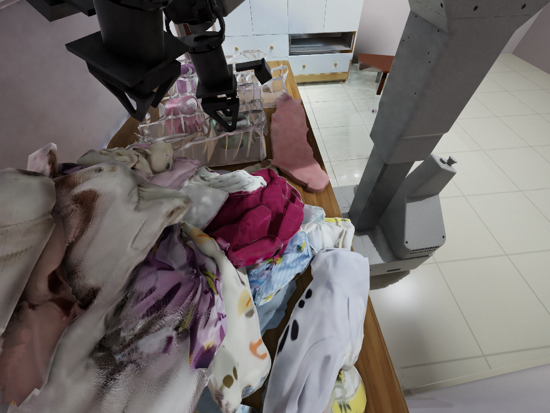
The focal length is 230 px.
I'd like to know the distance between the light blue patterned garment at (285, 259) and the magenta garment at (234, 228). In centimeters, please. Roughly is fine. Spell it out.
eight centimetres

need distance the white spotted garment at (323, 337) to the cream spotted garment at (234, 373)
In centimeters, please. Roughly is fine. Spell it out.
eleven centimetres

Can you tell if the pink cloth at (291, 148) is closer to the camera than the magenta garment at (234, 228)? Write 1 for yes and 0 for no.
0

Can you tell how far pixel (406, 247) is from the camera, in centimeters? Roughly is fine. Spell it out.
one hundred centimetres

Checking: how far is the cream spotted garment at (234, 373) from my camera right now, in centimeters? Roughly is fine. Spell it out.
twenty-three centimetres

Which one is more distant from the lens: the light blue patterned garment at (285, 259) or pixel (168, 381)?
the light blue patterned garment at (285, 259)

